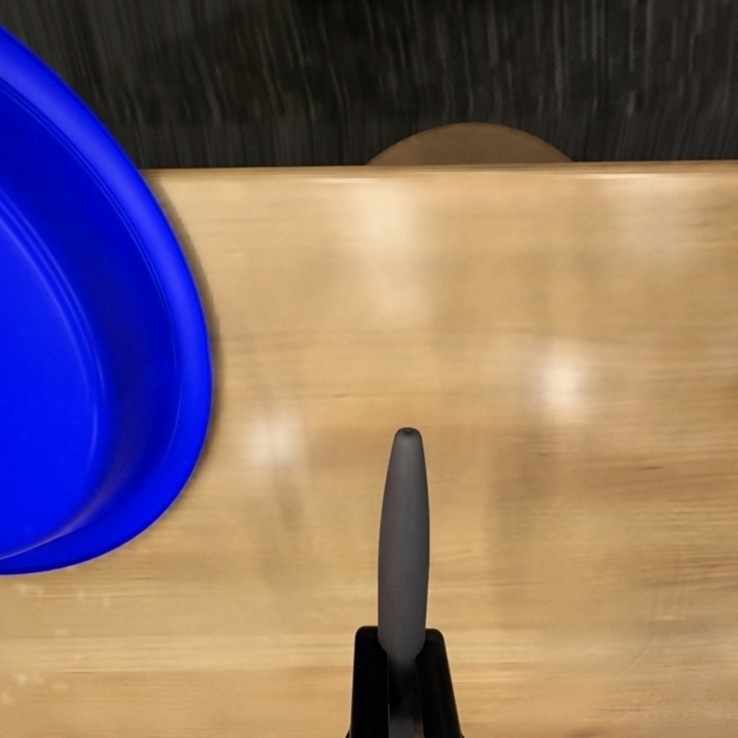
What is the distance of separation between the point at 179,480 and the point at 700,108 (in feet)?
4.33

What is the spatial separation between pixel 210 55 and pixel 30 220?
1090 millimetres

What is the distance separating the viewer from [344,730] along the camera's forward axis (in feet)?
0.81

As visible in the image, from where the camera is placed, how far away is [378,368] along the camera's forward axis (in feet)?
0.53

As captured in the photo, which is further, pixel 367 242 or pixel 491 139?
pixel 491 139

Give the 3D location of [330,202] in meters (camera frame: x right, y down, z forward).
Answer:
(-0.012, -0.052, 0.138)

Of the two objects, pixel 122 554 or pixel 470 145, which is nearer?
pixel 122 554

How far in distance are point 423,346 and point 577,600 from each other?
0.15m

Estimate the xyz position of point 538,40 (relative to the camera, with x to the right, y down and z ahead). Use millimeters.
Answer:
(365, -705, 941)

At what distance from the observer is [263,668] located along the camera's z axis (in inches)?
8.93

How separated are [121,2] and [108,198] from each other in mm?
1152

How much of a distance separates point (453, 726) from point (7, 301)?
152 millimetres

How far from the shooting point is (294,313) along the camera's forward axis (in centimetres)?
15.2

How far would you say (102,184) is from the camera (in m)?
0.14

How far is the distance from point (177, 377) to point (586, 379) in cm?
15.1

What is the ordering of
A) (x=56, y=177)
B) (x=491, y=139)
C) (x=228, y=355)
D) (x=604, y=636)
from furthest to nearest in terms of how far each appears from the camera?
(x=491, y=139)
(x=604, y=636)
(x=228, y=355)
(x=56, y=177)

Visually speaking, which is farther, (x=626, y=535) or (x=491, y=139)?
(x=491, y=139)

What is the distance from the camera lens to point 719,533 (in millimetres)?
189

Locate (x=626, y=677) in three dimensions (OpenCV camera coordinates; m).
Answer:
(0.138, 0.165, 0.228)

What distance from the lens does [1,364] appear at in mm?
133

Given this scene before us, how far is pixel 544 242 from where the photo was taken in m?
0.14

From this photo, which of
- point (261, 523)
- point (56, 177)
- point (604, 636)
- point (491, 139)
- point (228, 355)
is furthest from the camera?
point (491, 139)

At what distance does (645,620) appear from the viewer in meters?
0.21
